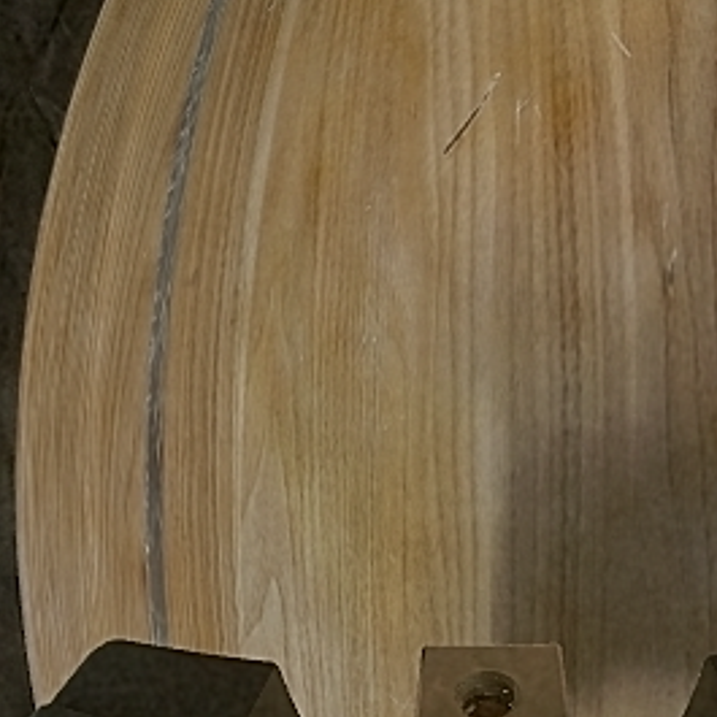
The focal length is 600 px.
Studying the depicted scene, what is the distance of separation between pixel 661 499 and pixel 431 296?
0.348 ft

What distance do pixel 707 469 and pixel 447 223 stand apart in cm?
12.4

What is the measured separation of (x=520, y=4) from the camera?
206 mm

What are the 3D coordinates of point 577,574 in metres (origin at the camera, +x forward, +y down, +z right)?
(0.166, 0.067, 0.065)

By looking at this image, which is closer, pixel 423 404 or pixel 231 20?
pixel 423 404

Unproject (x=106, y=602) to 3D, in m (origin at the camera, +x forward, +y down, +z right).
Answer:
(0.356, 0.156, -0.172)

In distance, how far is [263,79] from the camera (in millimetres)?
306

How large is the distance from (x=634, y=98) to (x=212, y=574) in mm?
275

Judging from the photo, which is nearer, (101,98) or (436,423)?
(436,423)

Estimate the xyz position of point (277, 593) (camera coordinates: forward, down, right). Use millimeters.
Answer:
(249, 101, -38)

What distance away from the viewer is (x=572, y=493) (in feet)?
0.561

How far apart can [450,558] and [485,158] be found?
0.467 ft

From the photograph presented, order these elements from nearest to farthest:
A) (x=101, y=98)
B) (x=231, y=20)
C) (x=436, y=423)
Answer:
(x=436, y=423) → (x=231, y=20) → (x=101, y=98)

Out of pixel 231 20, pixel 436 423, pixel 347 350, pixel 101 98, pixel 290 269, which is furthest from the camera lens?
pixel 101 98

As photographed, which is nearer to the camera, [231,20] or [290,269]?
[290,269]

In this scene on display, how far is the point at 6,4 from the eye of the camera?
1.608 ft

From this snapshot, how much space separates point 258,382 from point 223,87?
0.186 m

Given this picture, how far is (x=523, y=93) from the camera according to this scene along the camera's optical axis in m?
0.200

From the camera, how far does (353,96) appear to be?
257 millimetres

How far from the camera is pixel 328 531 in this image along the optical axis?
233 millimetres

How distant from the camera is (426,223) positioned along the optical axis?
0.722ft

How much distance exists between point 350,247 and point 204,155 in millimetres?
144

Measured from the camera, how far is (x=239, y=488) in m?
0.272
